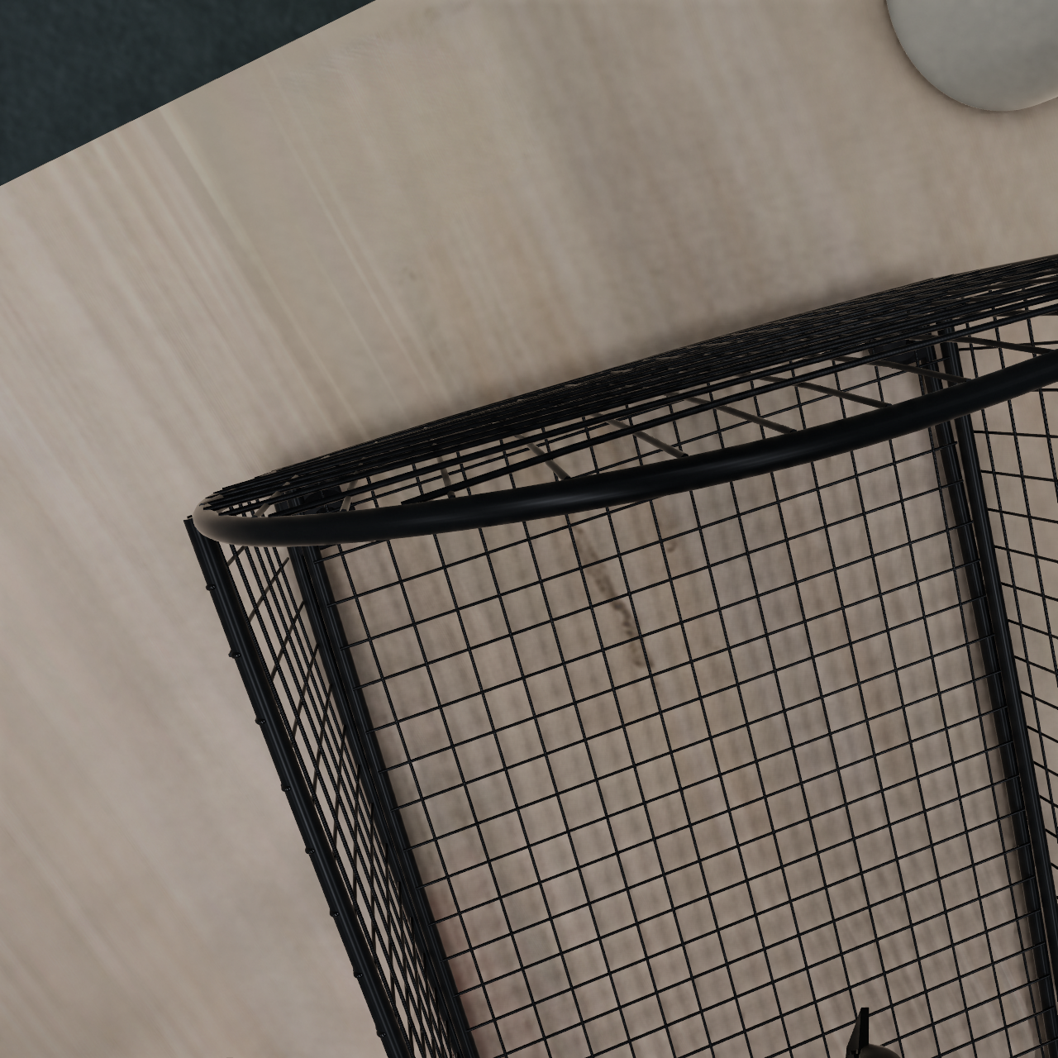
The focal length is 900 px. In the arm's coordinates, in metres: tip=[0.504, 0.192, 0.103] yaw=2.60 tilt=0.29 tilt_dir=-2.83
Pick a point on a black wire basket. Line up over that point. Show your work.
Black wire basket: at (895, 340)
Going straight down, the gripper lands at: (431, 629)
Gap right in the image ≈ 0.057 m
Gap up in the image ≈ 0.076 m
Image right, in the arm's axes = (cos(yaw), sin(yaw)) = (cos(2.60), sin(2.60)) = (-0.857, 0.516)
Image up, in the arm's axes = (-sin(yaw), cos(yaw)) = (-0.516, -0.857)
Move = gap right · image right + gap up · image up = 0.057 · (-0.857, 0.516) + 0.076 · (-0.516, -0.857) = (-0.088, -0.036) m
New position = tip + move = (0.504, 0.192) + (-0.088, -0.036) = (0.416, 0.156) m
Length of the move = √((-0.088)² + (-0.036)²) = 0.095 m
Lined up before the move (within 0.02 m)? 0.095 ≥ 0.02, so no
